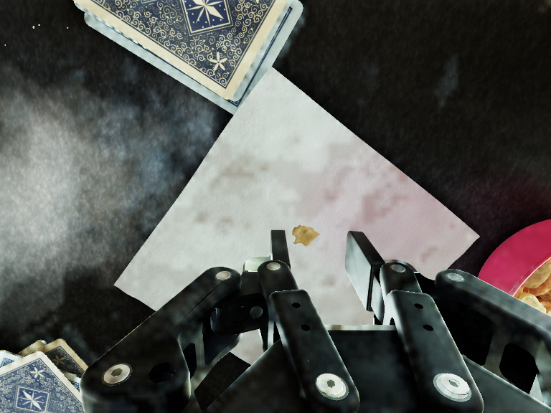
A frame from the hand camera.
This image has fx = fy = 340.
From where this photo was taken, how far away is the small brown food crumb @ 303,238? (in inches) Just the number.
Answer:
8.0
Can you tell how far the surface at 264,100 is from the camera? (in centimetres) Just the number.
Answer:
16.8
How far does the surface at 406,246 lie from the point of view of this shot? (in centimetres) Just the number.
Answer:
20.9
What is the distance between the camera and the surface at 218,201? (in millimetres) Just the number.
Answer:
196
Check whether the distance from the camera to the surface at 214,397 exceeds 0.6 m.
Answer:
nope
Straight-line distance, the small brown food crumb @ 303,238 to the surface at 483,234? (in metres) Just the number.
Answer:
0.116
